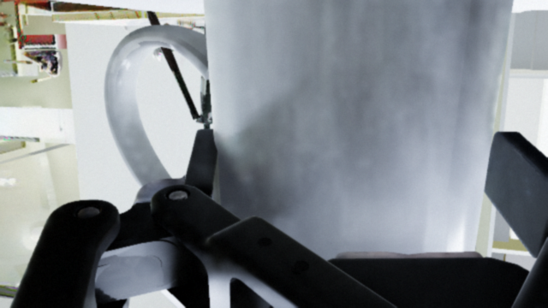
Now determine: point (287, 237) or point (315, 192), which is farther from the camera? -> Farther: point (315, 192)
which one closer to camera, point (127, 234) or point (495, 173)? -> Point (127, 234), it seems.
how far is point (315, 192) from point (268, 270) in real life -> About 0.035 metres apart.
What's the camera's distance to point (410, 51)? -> Approximately 0.109 metres.
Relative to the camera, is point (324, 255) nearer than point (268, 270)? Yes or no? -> No
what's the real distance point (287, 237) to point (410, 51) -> Straight line: 0.048 metres.
